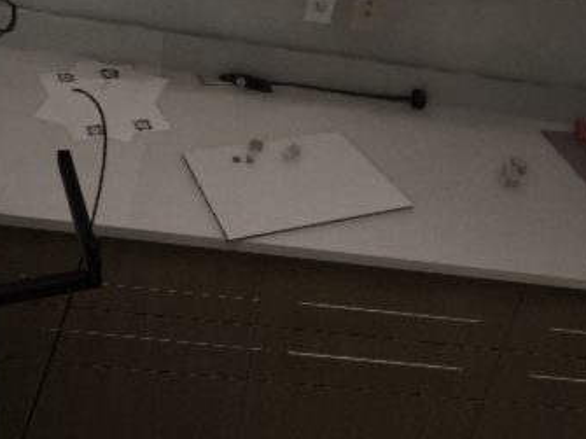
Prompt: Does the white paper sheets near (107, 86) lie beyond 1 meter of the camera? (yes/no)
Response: yes

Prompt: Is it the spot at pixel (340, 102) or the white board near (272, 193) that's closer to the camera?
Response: the white board near (272, 193)

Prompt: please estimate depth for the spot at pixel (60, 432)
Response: 2.38 meters

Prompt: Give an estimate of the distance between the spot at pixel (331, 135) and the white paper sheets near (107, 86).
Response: 0.53 meters

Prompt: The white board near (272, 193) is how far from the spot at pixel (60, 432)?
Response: 0.78 meters

